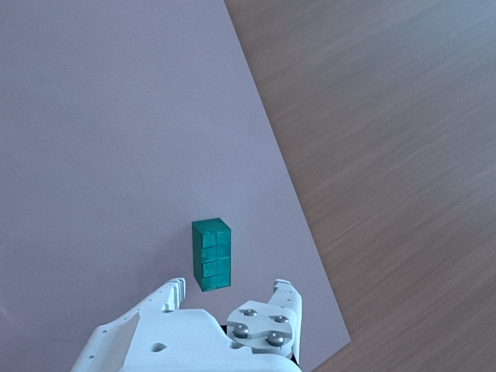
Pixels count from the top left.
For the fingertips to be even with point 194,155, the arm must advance 3 cm.
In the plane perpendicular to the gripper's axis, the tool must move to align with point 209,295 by 0 cm right and 3 cm down.
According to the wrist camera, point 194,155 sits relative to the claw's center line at 7 cm up.
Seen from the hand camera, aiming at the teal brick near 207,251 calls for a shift up.
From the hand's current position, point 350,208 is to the right.
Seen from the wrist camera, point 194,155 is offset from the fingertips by 1 cm left.
